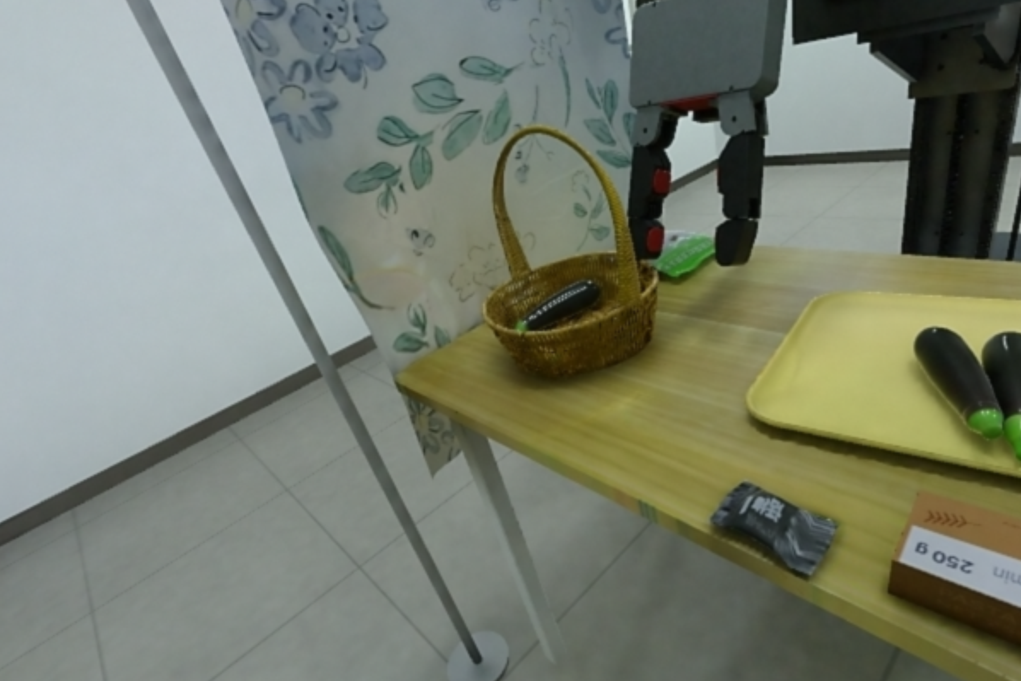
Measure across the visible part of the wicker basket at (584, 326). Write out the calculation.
Real span ≈ 28.1 cm
Edges: (563, 377), (582, 148)
Span in the image = sqrt((582 - 563)^2 + (377 - 148)^2) = 230 px
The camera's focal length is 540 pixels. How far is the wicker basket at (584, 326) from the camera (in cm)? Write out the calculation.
Distance = focal length * real span / span in the image = 540 * 28.1 / 230 = 66.0 cm
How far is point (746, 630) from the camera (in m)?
1.14
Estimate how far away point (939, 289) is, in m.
0.71
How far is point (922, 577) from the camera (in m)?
0.34
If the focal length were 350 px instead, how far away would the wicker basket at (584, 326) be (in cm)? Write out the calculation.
Distance = focal length * real span / span in the image = 350 * 28.1 / 230 = 42.8 cm
